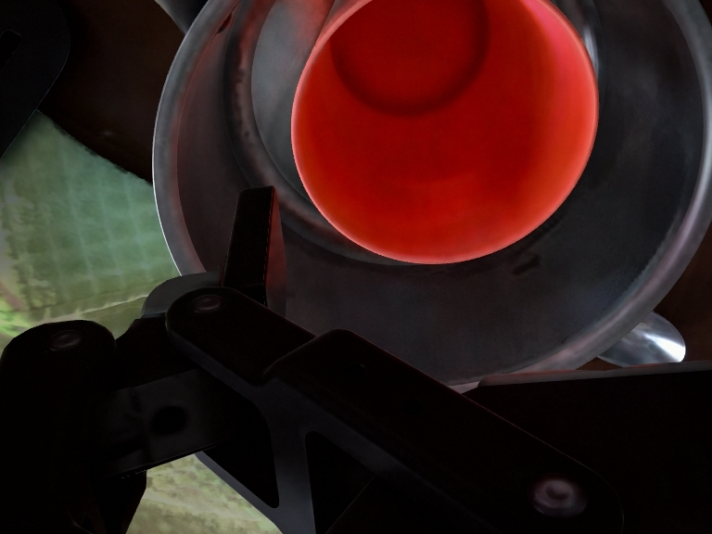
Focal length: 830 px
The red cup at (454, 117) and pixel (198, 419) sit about 18.6 cm from each other.
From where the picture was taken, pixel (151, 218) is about 30.1 cm away.
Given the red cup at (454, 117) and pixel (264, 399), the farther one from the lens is the red cup at (454, 117).
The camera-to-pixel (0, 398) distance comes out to 10.0 cm.
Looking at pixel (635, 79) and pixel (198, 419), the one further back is pixel (635, 79).
